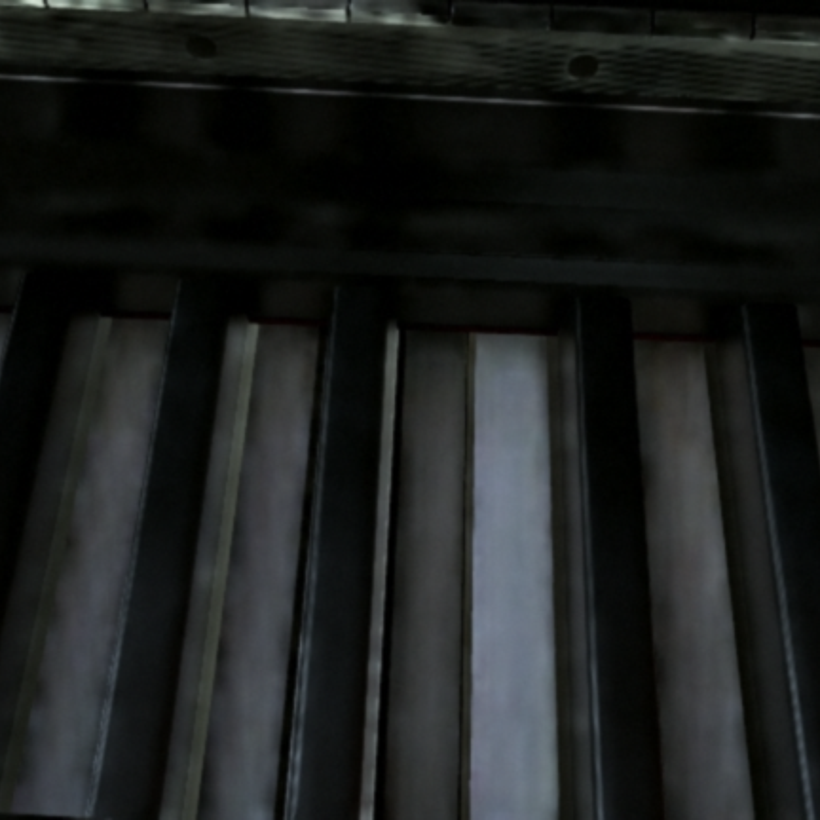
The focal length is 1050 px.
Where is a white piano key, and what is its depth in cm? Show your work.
Position in the image: (441, 420)
Endpoints: (395, 574), (461, 577)
Size in the image = sqrt((461 - 395)^2 + (577 - 574)^2) = 66 px
True size ≈ 1.1 cm
Distance = focal length * true size / size in the image = 1050 * 1.1 / 66 = 17.5 cm
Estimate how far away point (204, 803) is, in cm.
15.1
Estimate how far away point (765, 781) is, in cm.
15.3
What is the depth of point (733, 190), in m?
0.167
